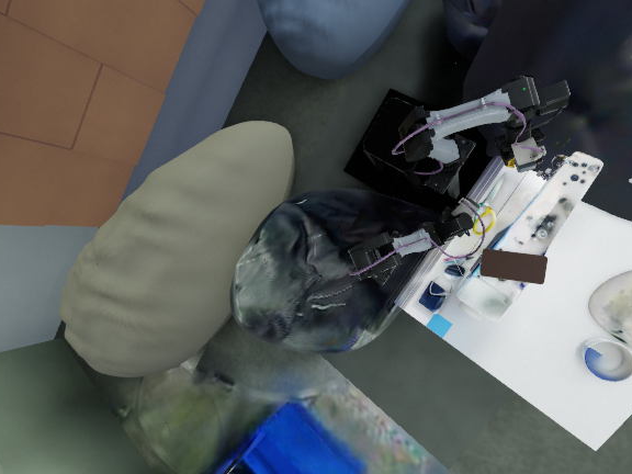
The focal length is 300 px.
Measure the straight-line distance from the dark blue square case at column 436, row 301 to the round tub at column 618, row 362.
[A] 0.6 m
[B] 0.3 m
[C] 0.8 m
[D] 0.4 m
[A] 0.6 m
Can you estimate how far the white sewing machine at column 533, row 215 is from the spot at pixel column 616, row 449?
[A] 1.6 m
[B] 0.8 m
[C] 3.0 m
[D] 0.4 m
[A] 1.6 m
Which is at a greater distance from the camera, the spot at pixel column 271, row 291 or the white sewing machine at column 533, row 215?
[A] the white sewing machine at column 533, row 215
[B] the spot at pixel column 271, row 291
[B] the spot at pixel column 271, row 291
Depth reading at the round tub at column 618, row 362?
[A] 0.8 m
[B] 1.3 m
[A] 0.8 m
